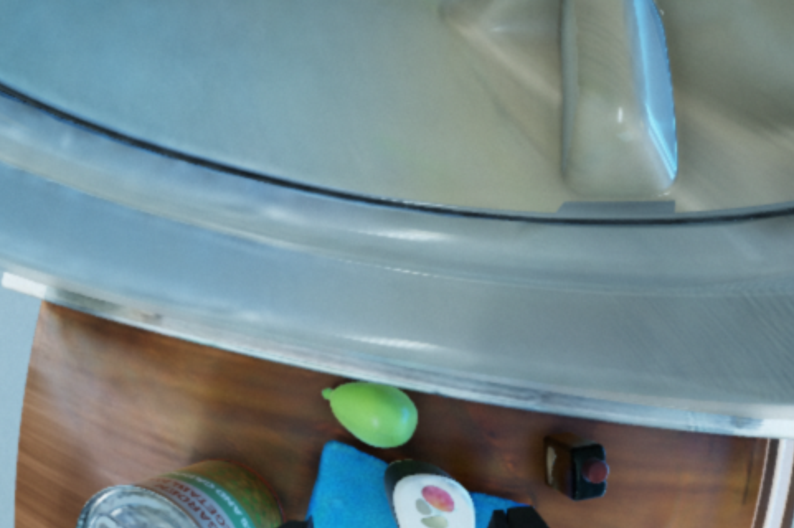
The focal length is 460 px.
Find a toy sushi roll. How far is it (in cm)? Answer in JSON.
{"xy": [439, 500], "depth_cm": 16.5}
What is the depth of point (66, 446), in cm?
22.1
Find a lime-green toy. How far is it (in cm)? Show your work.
Location: (365, 418)
Endpoints: (335, 414), (417, 414)
Size in pixels = 417 - 335 = 82 px
Real size ≈ 3.5 cm
Depth = focal length * real size / size in pixels = 460 * 3.5 / 82 = 19.6 cm
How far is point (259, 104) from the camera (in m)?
0.125
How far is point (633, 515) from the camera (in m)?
0.190
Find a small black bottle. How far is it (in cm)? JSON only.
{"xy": [560, 466], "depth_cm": 17.5}
